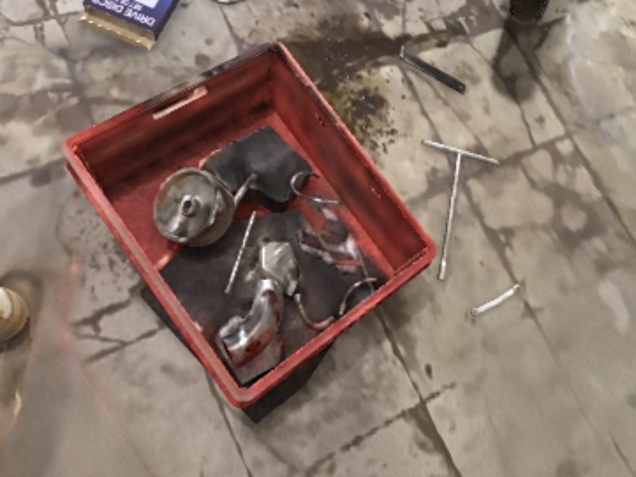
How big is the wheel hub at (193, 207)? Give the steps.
Real span: about 12.2 cm
Edges: (157, 195), (230, 219)
Span in pixels = sqrt((230 - 157)^2 + (219 - 195)^2) = 77 px
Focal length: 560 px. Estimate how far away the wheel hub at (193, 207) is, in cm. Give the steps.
Distance from the camera = focal length * real span / span in pixels = 560 * 12.2 / 77 = 88.7 cm
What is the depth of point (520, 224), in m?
1.08
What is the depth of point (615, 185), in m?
1.17
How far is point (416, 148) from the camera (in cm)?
107.4
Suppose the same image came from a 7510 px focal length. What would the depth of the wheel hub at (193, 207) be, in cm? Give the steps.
Distance from the camera = focal length * real span / span in pixels = 7510 * 12.2 / 77 = 1189.9 cm
